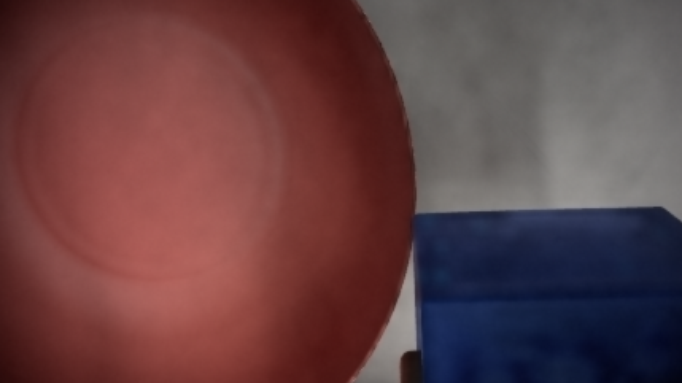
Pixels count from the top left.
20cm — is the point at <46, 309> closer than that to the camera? no
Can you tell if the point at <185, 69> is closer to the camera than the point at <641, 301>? no
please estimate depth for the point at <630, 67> 27.0cm
